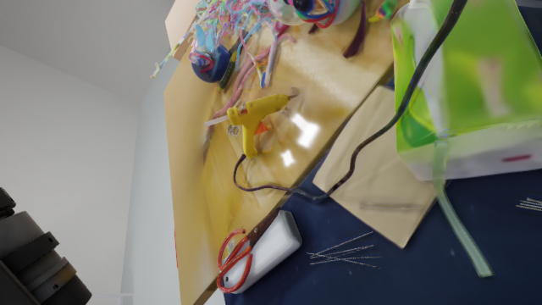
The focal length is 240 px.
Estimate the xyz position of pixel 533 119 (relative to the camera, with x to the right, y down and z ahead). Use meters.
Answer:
(0.173, -0.022, 0.160)

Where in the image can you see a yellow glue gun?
[246, 114]

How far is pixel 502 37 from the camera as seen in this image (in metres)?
0.18

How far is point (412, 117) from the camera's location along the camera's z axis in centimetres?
20.1

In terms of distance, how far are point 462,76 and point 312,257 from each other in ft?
0.81

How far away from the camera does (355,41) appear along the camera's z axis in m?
0.37

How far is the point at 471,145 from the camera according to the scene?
0.614 ft

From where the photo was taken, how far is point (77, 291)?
232 millimetres

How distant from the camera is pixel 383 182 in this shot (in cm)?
27.7

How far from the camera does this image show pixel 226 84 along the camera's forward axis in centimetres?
71.0

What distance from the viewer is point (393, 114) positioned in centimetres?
29.5

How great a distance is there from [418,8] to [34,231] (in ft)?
1.37

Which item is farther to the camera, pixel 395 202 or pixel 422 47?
pixel 395 202

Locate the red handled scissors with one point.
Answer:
(259, 232)

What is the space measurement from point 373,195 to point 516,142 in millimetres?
132

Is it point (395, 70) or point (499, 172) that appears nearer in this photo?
point (499, 172)

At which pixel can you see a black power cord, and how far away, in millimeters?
(450, 23), 130 millimeters

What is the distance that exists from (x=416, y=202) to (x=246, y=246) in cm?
24.1

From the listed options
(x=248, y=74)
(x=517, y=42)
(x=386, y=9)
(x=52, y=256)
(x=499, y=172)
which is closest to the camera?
(x=517, y=42)

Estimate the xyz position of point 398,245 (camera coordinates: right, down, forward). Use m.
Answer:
(0.128, 0.093, 0.244)
